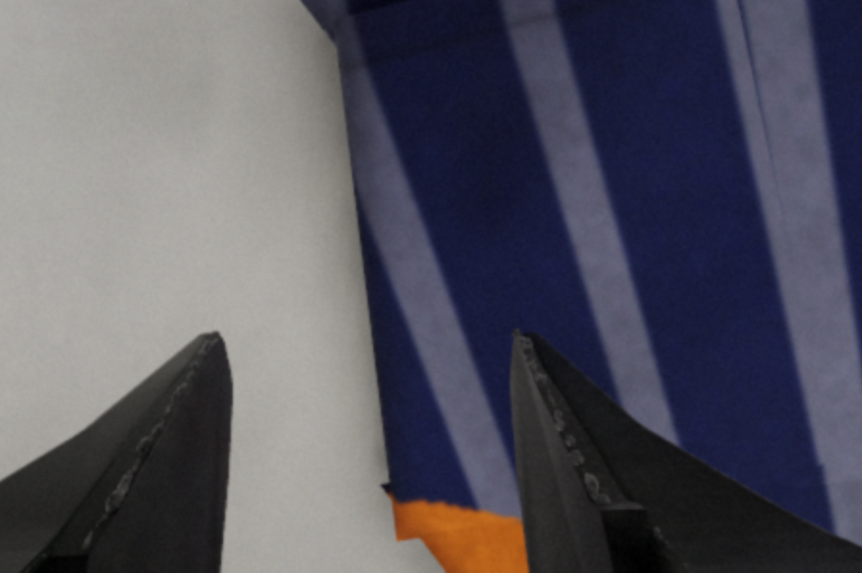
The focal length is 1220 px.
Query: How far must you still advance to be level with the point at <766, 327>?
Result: 1.3 cm
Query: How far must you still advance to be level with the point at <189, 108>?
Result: 4.2 cm
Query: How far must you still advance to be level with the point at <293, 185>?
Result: 3.6 cm
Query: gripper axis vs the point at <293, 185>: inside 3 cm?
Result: yes
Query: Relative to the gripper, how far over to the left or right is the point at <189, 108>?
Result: left: 2.5 cm
